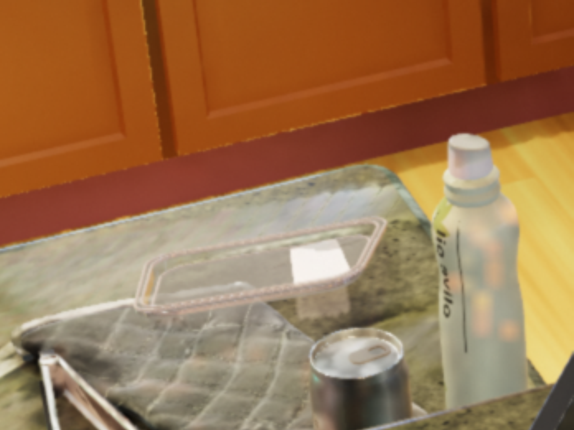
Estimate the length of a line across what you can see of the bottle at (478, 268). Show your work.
True size ≈ 4.6 cm
Endpoints: (439, 272), (517, 265)
Size in pixels = √((517 − 439)² + (272 − 265)²) = 78 px
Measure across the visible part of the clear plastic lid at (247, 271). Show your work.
True size ≈ 16.2 cm
Endpoints: (137, 291), (375, 249)
Size in pixels = √((375 − 137)² + (291 − 249)²) = 242 px
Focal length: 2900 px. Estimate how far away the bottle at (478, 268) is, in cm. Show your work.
Depth = focal length × true size ÷ size in pixels = 2900 × 4.6 ÷ 78 = 171.0 cm
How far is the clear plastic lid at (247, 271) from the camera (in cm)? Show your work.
Depth = focal length × true size ÷ size in pixels = 2900 × 16.2 ÷ 242 = 194.1 cm
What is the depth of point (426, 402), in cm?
182.9
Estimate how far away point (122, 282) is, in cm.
200.0
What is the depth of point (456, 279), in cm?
171.0
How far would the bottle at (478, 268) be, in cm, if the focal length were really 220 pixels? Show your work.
Depth = focal length × true size ÷ size in pixels = 220 × 4.6 ÷ 78 = 13.0 cm
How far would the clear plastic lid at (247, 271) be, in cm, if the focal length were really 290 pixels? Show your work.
Depth = focal length × true size ÷ size in pixels = 290 × 16.2 ÷ 242 = 19.4 cm
